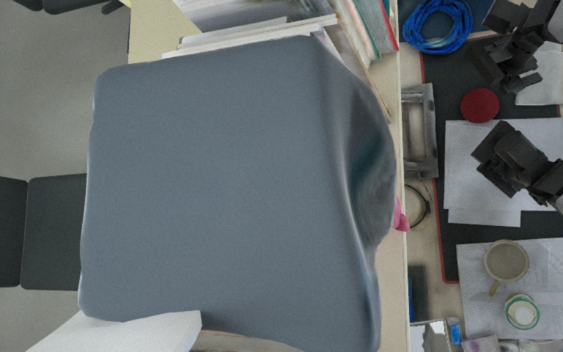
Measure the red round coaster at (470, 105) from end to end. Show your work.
True size ≈ 8.7 cm
Edges: (466, 119), (493, 92)
Apparent size = √((493 − 466)² + (119 − 92)²) = 38 px
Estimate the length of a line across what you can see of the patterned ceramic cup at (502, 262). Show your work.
True size ≈ 9.1 cm
Edges: (486, 273), (525, 249)
Apparent size = √((525 − 486)² + (273 − 249)²) = 46 px
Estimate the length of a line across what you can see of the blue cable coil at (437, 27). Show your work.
True size ≈ 16.7 cm
Edges: (403, 27), (471, 27)
Apparent size = 471 − 403 = 68 px
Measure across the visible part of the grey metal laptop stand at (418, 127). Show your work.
True size ≈ 23.4 cm
Edges: (417, 85), (421, 178)
Apparent size = √((421 − 417)² + (178 − 85)²) = 93 px
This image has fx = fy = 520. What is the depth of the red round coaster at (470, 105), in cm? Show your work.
Distance = focal length × true size ÷ apparent size = 520 × 8.7 ÷ 38 = 119.1 cm
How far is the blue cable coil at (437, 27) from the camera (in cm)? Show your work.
Distance = focal length × true size ÷ apparent size = 520 × 16.7 ÷ 68 = 127.7 cm
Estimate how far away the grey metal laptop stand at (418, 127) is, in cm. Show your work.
Distance = focal length × true size ÷ apparent size = 520 × 23.4 ÷ 93 = 130.8 cm
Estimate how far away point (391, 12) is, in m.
0.83
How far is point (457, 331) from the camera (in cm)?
116.4
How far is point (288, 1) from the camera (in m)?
0.65
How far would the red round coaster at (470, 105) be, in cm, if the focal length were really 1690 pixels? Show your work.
Distance = focal length × true size ÷ apparent size = 1690 × 8.7 ÷ 38 = 386.9 cm
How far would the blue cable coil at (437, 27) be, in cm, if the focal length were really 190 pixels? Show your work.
Distance = focal length × true size ÷ apparent size = 190 × 16.7 ÷ 68 = 46.7 cm
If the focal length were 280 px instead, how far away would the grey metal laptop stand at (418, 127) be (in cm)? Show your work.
Distance = focal length × true size ÷ apparent size = 280 × 23.4 ÷ 93 = 70.5 cm
